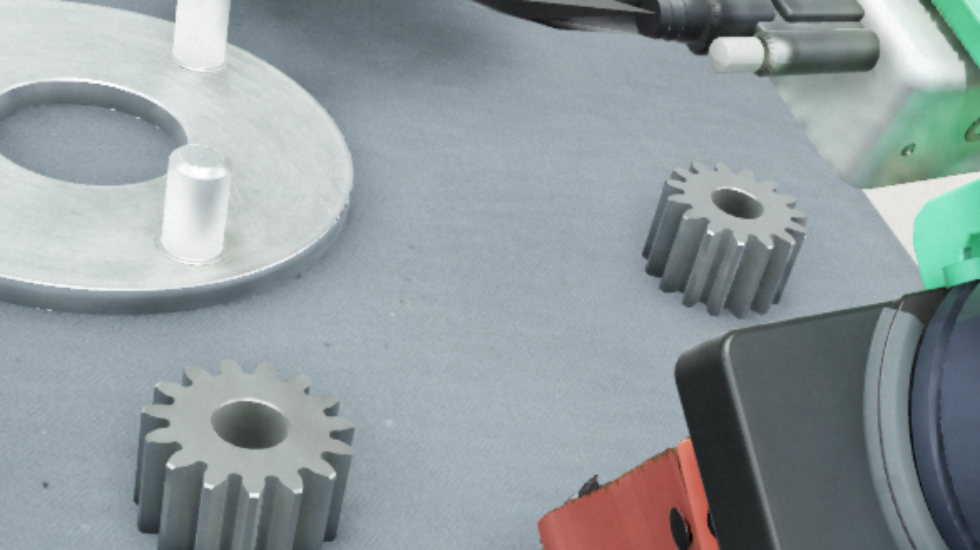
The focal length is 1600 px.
**Question:** Measure the width of the gear seen at (750,251) from the image.
1) 0.4 inches
2) 1.0 inches
3) 1.7 inches
4) 0.6 inches
**Answer:** 3

